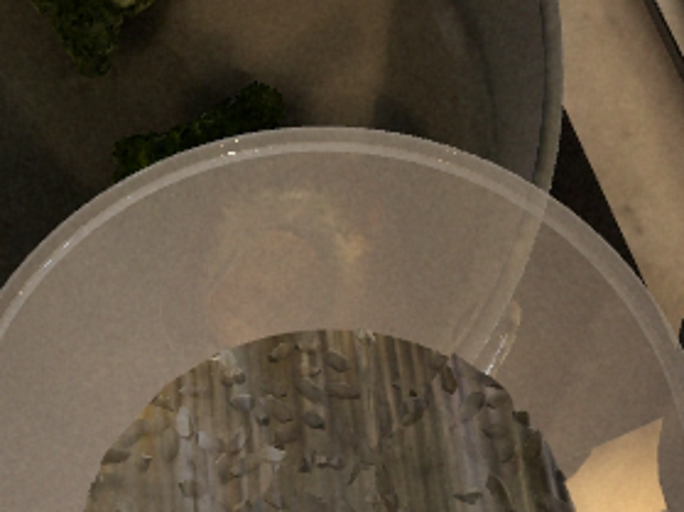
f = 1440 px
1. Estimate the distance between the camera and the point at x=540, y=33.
The estimated depth of the point at x=540, y=33 from the camera is 11.0in.
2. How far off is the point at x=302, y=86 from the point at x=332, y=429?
The segment joining the point at x=332, y=429 and the point at x=302, y=86 has a length of 8.8in.
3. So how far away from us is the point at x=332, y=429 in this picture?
Measured from the camera, the point at x=332, y=429 is 6.7in away.
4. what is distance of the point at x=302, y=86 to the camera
The point at x=302, y=86 has a depth from the camera of 15.1in.
